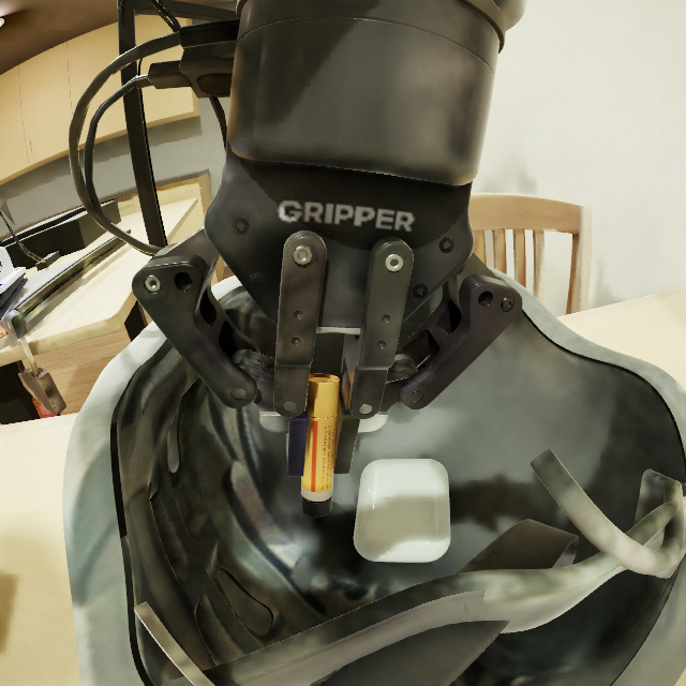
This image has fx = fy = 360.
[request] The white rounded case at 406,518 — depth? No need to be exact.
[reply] 0.14 m
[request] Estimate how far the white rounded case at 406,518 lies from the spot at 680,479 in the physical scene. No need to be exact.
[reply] 0.11 m
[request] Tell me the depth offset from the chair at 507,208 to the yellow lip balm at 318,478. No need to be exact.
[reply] -0.39 m
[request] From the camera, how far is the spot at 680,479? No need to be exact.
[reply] 0.07 m
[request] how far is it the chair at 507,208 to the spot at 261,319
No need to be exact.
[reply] 0.53 m
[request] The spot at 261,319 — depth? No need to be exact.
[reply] 0.19 m
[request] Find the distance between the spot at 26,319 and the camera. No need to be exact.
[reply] 0.34 m
